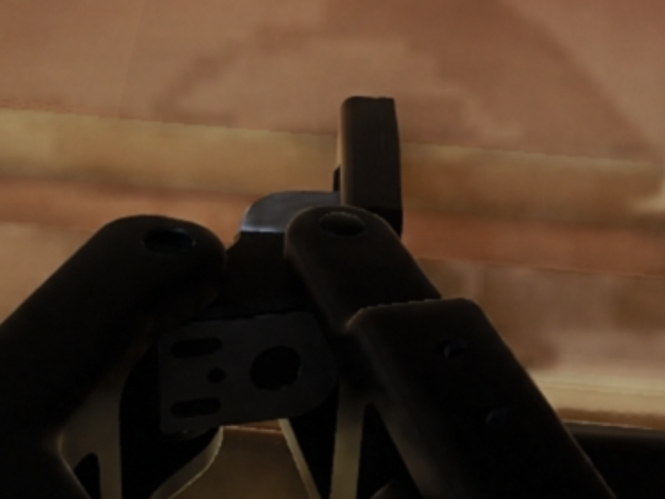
Out of pixel (236,437) and pixel (300,170), the one further from the camera is pixel (300,170).
The estimated depth of pixel (255,239) from the camera is one hundred twenty-nine millimetres.
Seen from the camera, pixel (369,398) lies at a depth of ninety-eight millimetres.
Seen from the camera, pixel (268,227) lies at a depth of one hundred thirty-one millimetres.
Pixel (375,478) has a depth from the camera of one hundred five millimetres.
Pixel (246,104) appears at a camera distance of one hundred eighty-three millimetres.
